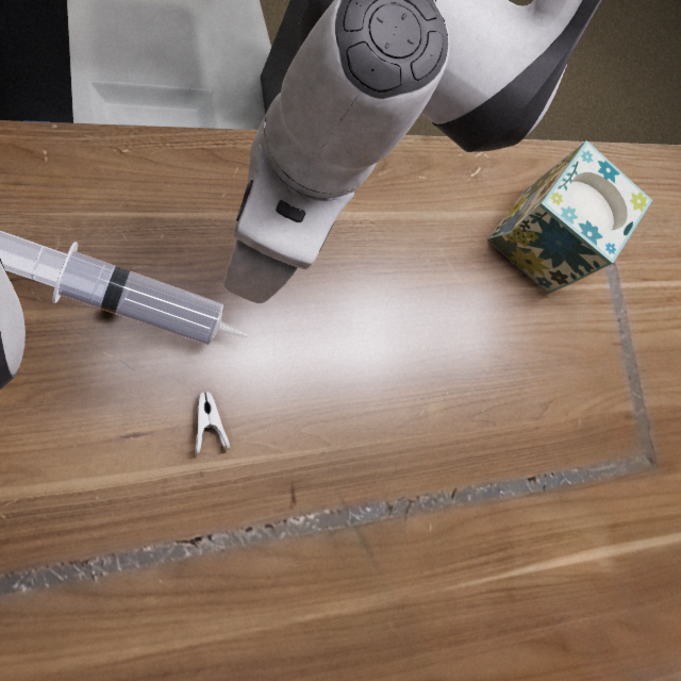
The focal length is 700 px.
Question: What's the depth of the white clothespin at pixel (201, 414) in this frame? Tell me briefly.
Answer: 73.6 cm, roughly.

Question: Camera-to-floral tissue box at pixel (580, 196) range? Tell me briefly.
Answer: I'd estimate 84.5 cm.

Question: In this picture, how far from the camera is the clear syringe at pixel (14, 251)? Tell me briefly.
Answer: It's about 69.1 cm away.

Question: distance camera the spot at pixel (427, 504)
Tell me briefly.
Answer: The camera is 81.3 cm from the spot at pixel (427, 504).

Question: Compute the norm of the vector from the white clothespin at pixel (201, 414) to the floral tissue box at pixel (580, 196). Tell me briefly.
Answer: Around 51.2 cm.

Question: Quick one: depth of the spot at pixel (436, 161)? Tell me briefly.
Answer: Roughly 91.7 cm from the viewpoint.

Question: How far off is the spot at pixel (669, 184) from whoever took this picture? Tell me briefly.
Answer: Roughly 104.4 cm.

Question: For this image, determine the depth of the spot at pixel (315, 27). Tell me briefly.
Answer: It's 41.9 cm away.

